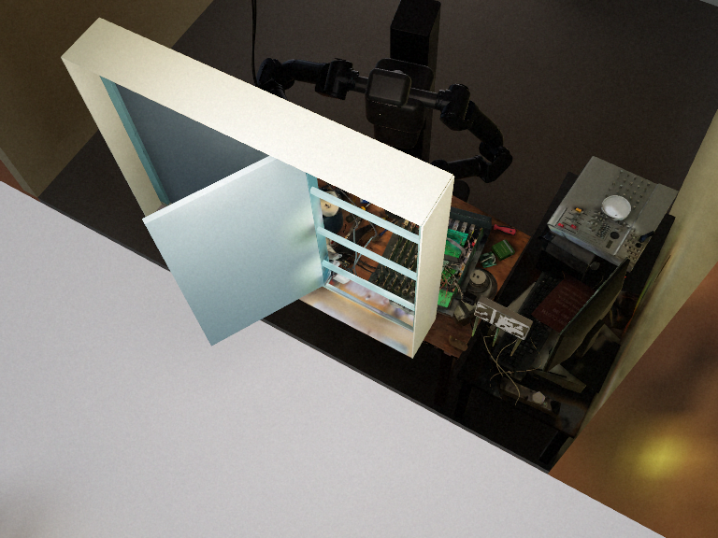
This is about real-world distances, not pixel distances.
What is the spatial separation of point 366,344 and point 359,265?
766mm

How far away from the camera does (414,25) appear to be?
282.5cm

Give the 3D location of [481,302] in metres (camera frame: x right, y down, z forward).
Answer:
(0.392, 0.107, 2.496)

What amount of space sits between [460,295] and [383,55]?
2.19 meters

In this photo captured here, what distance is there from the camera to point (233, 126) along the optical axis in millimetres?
2080

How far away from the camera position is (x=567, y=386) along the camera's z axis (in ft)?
10.15

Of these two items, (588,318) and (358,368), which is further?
(358,368)

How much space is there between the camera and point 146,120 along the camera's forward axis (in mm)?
2522

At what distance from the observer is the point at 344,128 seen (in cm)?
206.4

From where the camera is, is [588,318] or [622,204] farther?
[622,204]

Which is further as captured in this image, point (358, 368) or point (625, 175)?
point (358, 368)

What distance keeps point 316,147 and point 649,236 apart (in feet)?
5.21

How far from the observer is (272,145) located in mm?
2047

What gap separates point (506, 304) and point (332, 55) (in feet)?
7.11

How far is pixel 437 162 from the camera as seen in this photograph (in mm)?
2950

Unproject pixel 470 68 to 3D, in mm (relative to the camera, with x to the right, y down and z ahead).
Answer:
(665, -1194, 4624)

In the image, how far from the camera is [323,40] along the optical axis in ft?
15.64
